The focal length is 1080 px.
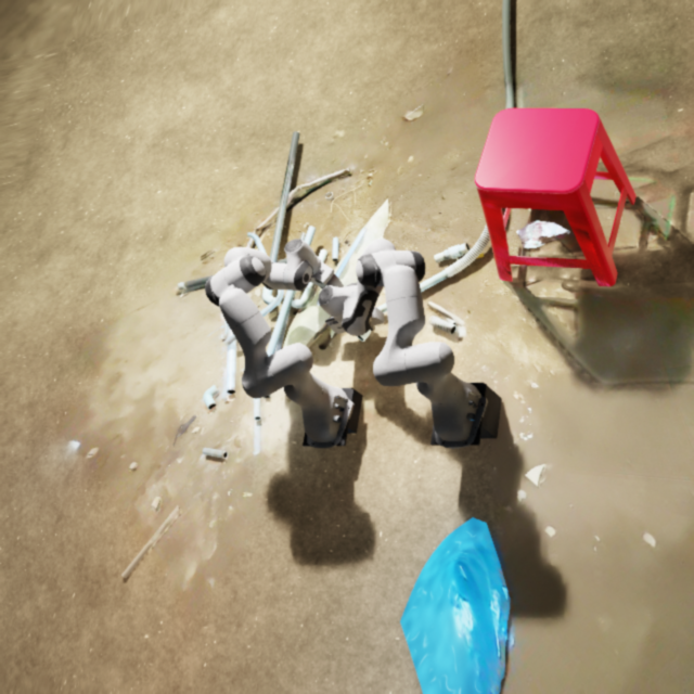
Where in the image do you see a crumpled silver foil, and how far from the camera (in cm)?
(538,232), 371.9 cm

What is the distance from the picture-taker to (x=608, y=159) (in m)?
3.42

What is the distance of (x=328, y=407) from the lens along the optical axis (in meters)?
3.65

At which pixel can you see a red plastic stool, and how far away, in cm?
[517,167], 330.4 cm

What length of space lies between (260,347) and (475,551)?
0.94 m

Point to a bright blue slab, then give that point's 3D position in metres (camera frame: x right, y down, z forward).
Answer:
(457,633), at (0.336, 0.877, 3.315)

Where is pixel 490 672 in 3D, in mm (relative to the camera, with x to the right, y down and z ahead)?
(429, 973, 3239)

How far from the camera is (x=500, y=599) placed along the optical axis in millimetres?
3313

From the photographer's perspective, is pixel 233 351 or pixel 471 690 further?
pixel 233 351

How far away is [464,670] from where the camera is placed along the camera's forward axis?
3272 mm

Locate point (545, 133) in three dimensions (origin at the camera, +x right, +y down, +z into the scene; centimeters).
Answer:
(61.0, -65.4, 332.7)

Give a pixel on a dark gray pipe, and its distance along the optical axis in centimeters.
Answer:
(296, 135), 455.2 centimeters

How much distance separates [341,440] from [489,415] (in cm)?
51.8

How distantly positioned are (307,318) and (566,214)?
1.16m

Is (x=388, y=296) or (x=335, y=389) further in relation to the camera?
(x=335, y=389)

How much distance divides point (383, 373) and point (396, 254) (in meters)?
0.38

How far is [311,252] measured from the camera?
3900mm

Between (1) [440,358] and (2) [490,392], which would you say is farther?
(2) [490,392]

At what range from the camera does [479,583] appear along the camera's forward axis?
3.34 meters

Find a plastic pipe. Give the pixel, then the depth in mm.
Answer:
(508, 7), 4260 mm

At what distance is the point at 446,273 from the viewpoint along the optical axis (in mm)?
3823

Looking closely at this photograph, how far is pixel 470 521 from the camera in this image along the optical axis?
3.47 meters
